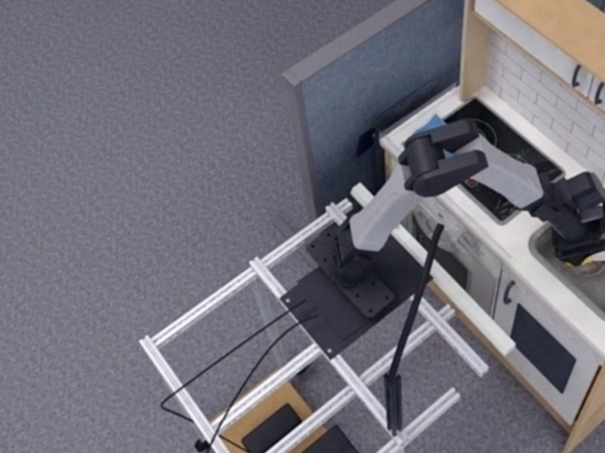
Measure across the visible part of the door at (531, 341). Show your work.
Physical size ≈ 25.6 cm
Opposite edges: (496, 305), (585, 395)
Size in pixels = √((585 − 496)² + (395 − 305)²) = 127 px
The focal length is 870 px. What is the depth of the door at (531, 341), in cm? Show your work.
Distance from the camera = focal length × physical size / size in pixels = 870 × 25.6 / 127 = 175.4 cm
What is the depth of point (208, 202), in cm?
259.1
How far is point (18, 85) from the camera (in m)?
2.912
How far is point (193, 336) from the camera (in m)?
2.338
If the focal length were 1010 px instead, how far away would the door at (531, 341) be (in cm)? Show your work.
Distance from the camera = focal length × physical size / size in pixels = 1010 × 25.6 / 127 = 203.6 cm
